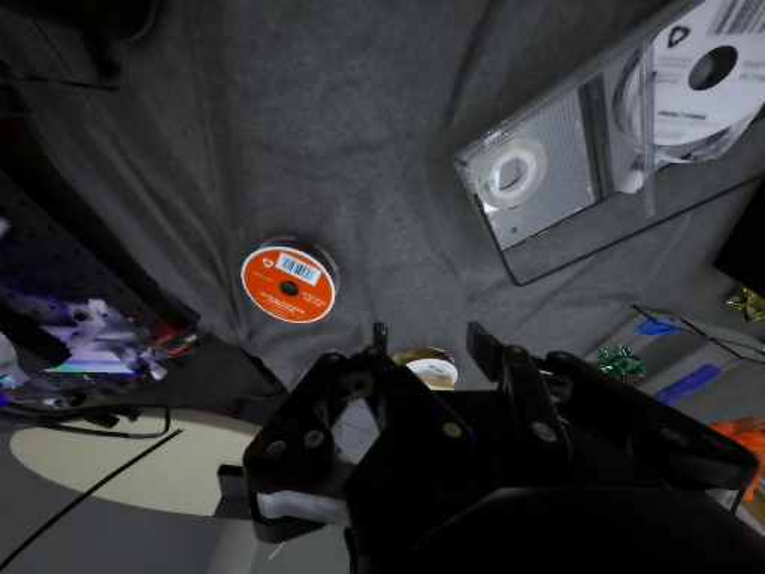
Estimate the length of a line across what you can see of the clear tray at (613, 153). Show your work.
True size ≈ 13.3 cm
Edge pixels: (578, 67), (652, 228)
Apparent size = √((652 − 578)² + (228 − 67)²) = 177 px
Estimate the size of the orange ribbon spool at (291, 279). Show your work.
True size ≈ 9.7 cm
Edge pixels: (243, 263), (336, 294)
Apparent size = √((336 − 243)² + (294 − 263)²) = 98 px
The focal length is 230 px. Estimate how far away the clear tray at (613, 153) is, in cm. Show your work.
Depth = focal length × true size / apparent size = 230 × 13.3 / 177 = 17.3 cm
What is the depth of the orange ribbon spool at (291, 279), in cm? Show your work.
Depth = focal length × true size / apparent size = 230 × 9.7 / 98 = 22.8 cm
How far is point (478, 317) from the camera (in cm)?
30.8
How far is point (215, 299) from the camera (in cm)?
26.7
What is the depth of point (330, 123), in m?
0.186
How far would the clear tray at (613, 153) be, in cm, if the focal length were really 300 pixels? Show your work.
Depth = focal length × true size / apparent size = 300 × 13.3 / 177 = 22.5 cm
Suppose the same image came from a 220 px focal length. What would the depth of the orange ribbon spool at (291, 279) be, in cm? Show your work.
Depth = focal length × true size / apparent size = 220 × 9.7 / 98 = 21.8 cm
